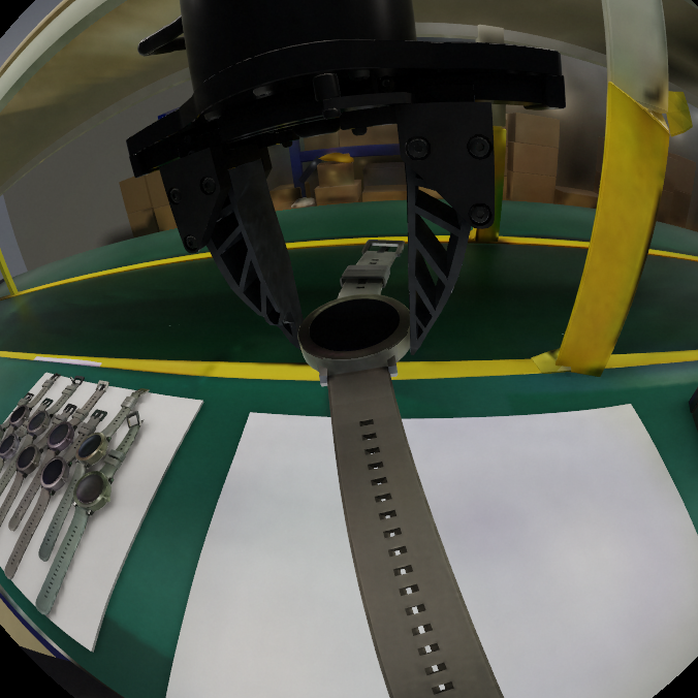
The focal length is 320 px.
Estimate the distance from the camera to the white mat near (141,476).
Answer: 26.0 centimeters
From the viewpoint of this shot, is the watch near (343,345) under 7.7 centimeters away? (yes/no)
Answer: No
Of the spot at pixel (229,602) and the spot at pixel (45,459), which sits deeper in the scene?
Answer: The spot at pixel (45,459)
Compute the depth of the spot at pixel (406,5) in camera coordinates.
Answer: 4.5 centimeters
What distance is the spot at pixel (632,565) from the camera at?
Answer: 13.7 centimeters
Depth-wise, how much farther is the spot at pixel (57,429) than the spot at pixel (215,171)?
Answer: 21.3 centimeters
